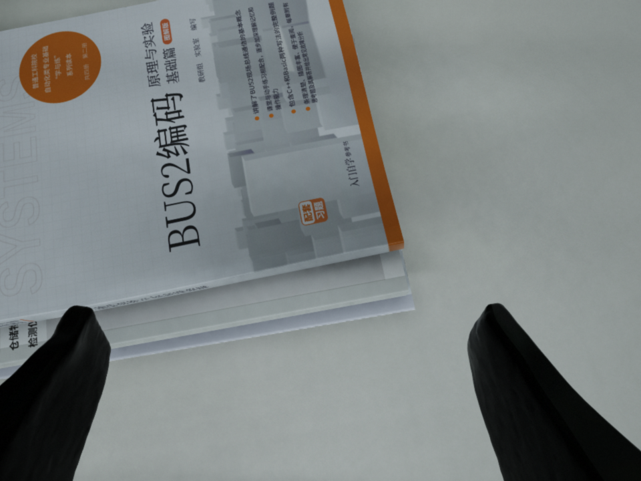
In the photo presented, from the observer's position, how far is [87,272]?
0.756 ft

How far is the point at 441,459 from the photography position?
0.286 m

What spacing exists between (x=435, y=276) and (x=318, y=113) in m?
0.138

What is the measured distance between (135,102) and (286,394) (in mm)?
207

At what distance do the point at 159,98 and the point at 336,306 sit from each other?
160 millimetres

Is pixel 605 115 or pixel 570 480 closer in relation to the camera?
pixel 570 480

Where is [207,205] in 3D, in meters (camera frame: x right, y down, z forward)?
(-0.063, -0.019, 0.241)

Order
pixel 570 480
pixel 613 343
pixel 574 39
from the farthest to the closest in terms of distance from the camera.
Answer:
1. pixel 574 39
2. pixel 613 343
3. pixel 570 480

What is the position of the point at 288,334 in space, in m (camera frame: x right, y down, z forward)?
(-0.023, 0.064, 0.302)

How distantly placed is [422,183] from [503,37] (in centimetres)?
13.8

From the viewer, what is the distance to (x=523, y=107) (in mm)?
342

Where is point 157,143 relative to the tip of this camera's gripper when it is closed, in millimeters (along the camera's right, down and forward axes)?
(-86, -79, 128)

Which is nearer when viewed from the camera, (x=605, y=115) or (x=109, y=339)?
(x=109, y=339)

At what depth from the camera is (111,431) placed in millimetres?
286

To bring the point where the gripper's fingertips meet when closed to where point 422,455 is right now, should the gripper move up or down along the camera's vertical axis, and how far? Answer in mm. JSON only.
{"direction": "down", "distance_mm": 112}

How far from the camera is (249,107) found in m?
0.256

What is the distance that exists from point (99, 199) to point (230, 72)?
4.18 inches

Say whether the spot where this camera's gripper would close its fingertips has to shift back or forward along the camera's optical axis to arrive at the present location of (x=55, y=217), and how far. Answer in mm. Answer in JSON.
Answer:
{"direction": "forward", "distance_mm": 116}

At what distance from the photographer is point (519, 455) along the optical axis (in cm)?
10.4

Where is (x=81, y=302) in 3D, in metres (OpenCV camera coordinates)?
(-0.127, 0.033, 0.227)

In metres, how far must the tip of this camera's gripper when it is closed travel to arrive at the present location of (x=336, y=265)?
0.130

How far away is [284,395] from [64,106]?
22.7 cm

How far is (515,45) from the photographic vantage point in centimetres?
35.4

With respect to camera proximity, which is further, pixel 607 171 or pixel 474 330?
pixel 607 171

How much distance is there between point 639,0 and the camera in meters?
0.364

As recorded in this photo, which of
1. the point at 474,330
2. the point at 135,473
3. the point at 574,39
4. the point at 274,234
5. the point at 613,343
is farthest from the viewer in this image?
the point at 574,39

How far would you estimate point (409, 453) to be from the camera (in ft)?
0.941
